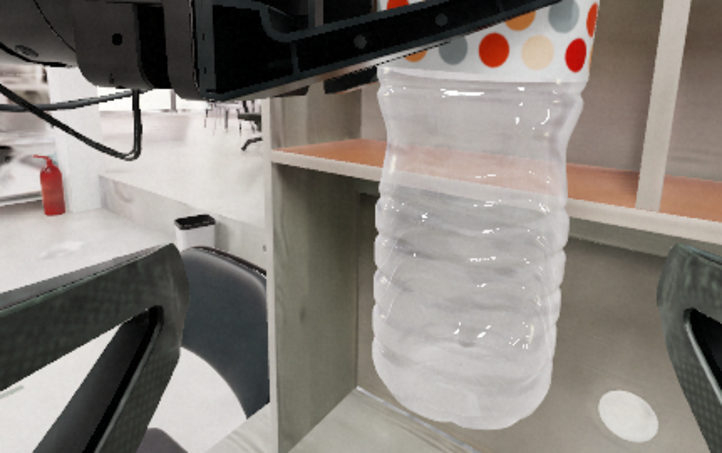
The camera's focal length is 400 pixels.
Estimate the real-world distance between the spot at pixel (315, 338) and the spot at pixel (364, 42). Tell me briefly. 17.6 inches or so.
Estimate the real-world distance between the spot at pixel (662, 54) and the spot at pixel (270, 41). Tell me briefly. 7.6 inches or so.
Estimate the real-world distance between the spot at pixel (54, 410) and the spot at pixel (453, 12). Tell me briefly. 77.5 inches or so.
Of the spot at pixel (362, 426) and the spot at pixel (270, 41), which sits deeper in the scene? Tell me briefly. the spot at pixel (362, 426)
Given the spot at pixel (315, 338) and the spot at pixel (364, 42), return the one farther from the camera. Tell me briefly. My answer is the spot at pixel (315, 338).
